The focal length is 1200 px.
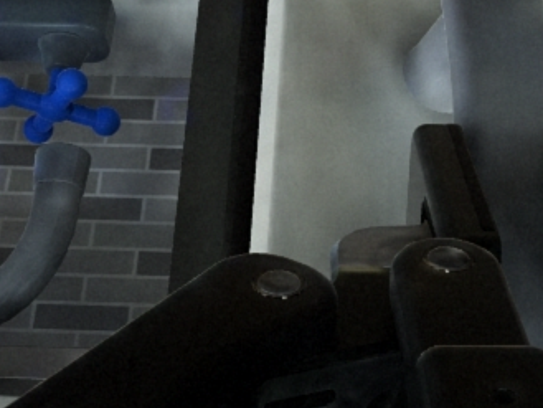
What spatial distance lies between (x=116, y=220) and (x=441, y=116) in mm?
402

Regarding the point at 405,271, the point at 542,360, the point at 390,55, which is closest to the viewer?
the point at 542,360

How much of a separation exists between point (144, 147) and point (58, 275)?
0.077 meters

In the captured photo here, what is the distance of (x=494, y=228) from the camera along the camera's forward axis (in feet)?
0.452

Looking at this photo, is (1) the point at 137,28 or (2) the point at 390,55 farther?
(1) the point at 137,28

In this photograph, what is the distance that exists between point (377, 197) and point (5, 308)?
0.310 meters

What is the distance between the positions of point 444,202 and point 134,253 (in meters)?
0.447

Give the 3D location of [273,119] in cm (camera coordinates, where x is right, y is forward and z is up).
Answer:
(0.0, 19.5, 1.4)

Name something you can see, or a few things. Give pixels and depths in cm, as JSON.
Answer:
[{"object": "blue tap", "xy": [51, 101], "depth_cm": 53.9}]

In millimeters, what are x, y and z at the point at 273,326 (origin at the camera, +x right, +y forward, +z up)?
(0, 115, -12)

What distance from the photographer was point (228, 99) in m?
0.295

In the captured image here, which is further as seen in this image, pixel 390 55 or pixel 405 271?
pixel 390 55

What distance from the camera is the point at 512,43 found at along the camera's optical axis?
0.583 ft

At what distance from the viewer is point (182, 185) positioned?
0.285 m

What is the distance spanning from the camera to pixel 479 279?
122 millimetres

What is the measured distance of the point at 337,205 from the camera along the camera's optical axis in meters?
0.190

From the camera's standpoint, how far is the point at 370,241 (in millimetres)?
141

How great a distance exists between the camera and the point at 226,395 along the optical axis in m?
0.112
